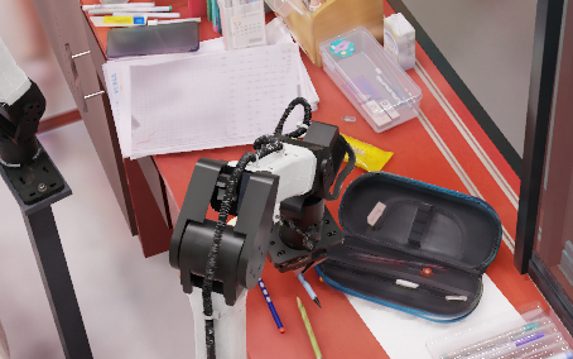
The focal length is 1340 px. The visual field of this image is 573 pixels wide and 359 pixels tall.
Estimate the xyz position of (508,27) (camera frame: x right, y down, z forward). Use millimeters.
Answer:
(546, -377, 3358)

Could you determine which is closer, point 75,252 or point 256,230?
point 256,230

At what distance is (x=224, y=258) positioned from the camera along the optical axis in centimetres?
142.5

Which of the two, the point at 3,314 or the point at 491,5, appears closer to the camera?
the point at 3,314

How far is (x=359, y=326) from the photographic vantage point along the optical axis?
1844 millimetres

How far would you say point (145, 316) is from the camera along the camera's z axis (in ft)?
9.270

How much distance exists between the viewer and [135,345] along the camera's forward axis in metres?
2.777

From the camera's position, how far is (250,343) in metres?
1.835

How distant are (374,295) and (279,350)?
0.151 m

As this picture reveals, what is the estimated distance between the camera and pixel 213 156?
2.072m

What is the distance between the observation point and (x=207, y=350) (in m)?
1.508

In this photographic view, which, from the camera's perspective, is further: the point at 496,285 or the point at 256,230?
the point at 496,285

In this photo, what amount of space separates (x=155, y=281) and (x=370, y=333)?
1122 millimetres

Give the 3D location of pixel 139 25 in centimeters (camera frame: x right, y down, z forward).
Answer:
(-25.1, -26.3, 227.3)

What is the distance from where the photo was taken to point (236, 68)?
2.169 m

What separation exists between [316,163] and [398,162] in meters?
0.433

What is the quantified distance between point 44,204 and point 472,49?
5.132 feet
